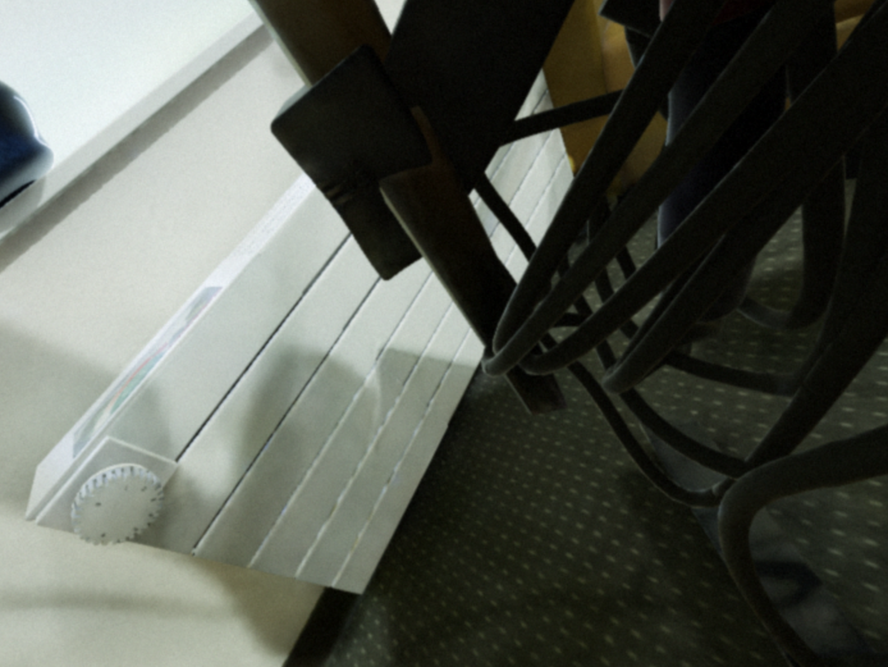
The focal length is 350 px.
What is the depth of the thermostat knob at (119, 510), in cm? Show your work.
Actual size ≈ 6.0 cm
Edge pixels: (103, 473), (131, 538)
Apparent size = √((131 - 103)² + (538 - 473)²) = 71 px
Depth = focal length × actual size / apparent size = 350 × 6.0 / 71 = 29.6 cm
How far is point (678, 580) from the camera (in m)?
0.483
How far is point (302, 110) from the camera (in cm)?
7.2
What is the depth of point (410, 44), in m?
0.065
